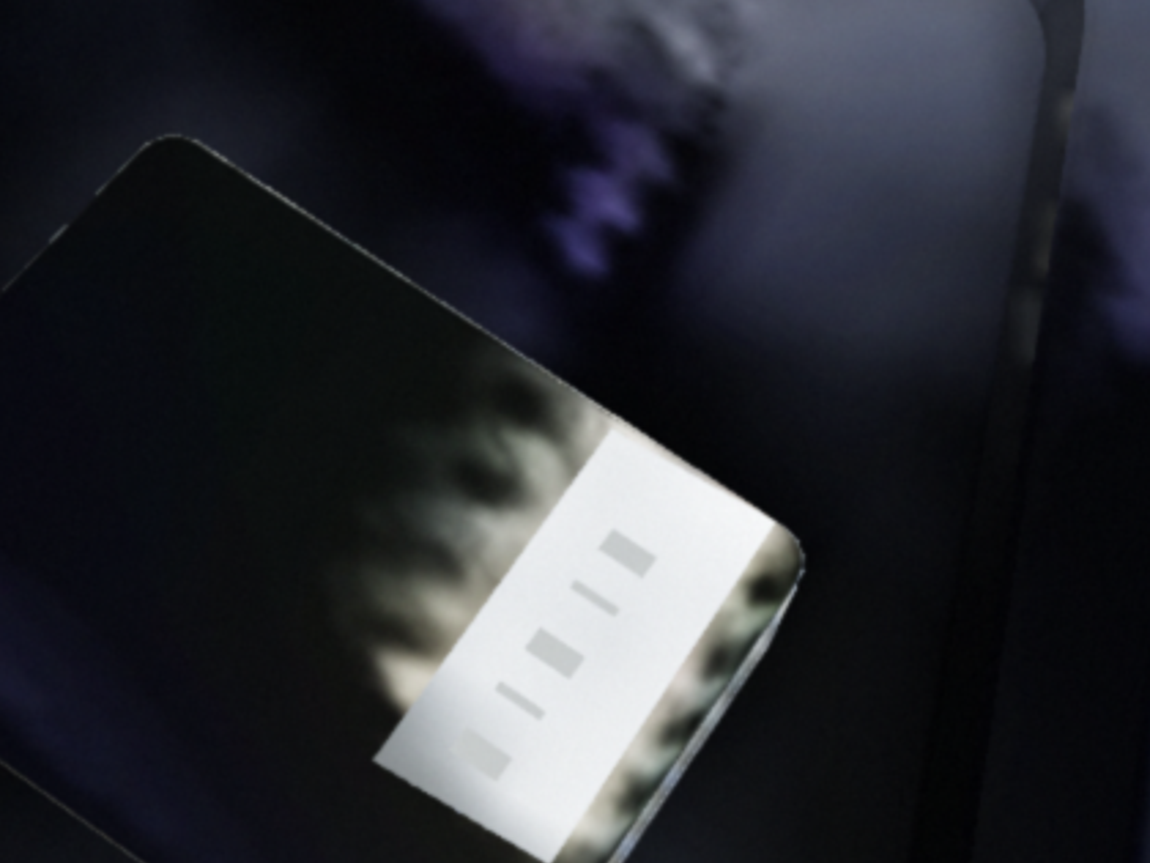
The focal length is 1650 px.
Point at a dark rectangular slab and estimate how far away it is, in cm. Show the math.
Location: (327, 708)
Endpoints: (101, 834), (467, 320)
Span in pixels = sqrt((467 - 101)^2 + (834 - 320)^2) = 631 px
Actual span: about 11.2 cm
Depth = focal length * actual span / span in pixels = 1650 * 11.2 / 631 = 29.3 cm
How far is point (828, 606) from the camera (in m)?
0.36
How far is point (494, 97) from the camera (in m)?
0.40
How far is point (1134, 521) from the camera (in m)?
0.35
